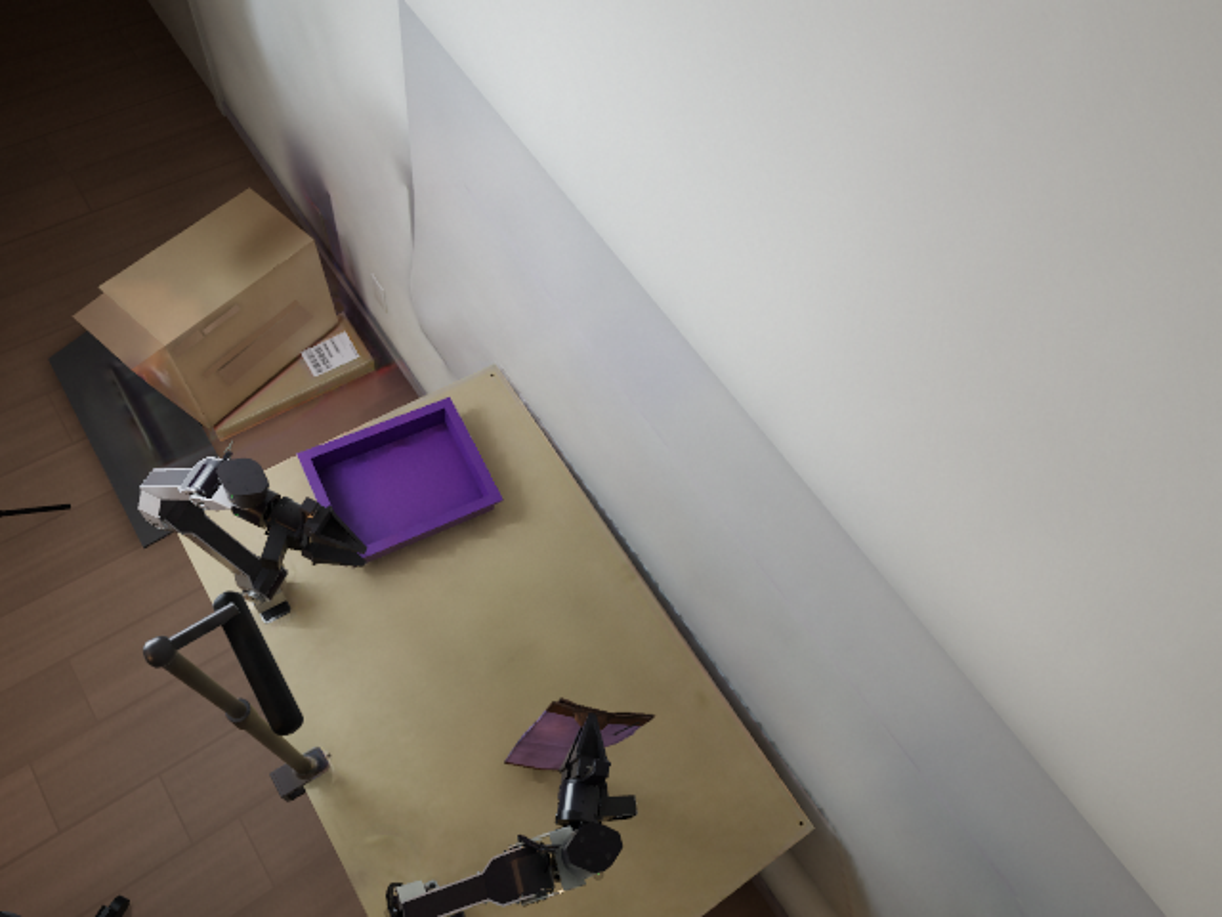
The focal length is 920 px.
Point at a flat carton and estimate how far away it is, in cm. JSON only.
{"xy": [308, 371], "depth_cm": 290.6}
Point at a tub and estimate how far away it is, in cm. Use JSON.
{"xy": [369, 486], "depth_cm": 198.1}
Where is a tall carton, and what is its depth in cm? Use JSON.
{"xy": [195, 341], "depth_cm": 246.8}
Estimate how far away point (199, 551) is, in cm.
187.3
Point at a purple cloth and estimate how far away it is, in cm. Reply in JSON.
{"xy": [564, 721], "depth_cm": 133.6}
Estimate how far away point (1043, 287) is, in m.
0.818
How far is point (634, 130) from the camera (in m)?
1.238
